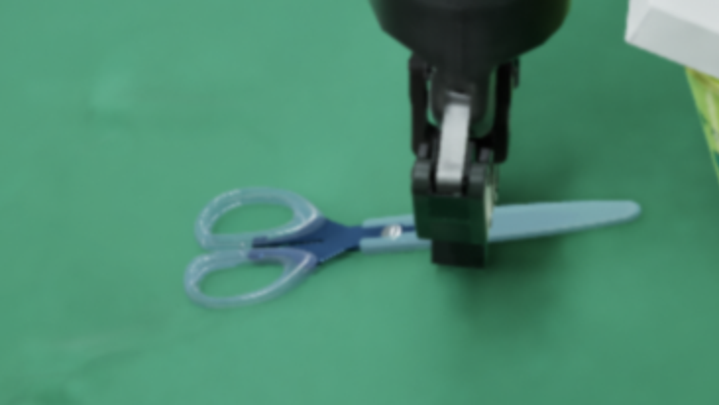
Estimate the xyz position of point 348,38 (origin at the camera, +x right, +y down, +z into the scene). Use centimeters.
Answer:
(-0.5, -7.1, 127.1)

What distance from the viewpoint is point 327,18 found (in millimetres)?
1284

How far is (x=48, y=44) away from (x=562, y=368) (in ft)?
1.087

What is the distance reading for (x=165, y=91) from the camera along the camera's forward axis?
50.46 inches

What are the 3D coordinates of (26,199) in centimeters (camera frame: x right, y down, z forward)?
(-14.1, -0.1, 126.1)

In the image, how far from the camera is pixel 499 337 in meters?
1.132

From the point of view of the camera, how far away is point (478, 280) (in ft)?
3.781

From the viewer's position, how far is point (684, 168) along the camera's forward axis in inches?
45.70

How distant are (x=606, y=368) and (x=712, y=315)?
4.5 cm

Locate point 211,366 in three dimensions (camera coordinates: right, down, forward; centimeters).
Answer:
(-5.8, 6.4, 115.9)

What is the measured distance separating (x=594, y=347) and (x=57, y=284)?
0.783 ft

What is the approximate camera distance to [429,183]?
1.062m

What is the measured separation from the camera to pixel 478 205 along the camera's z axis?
106.2 cm

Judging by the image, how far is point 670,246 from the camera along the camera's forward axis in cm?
113.8

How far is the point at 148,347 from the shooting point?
117.1 cm

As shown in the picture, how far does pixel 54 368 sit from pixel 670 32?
0.318m
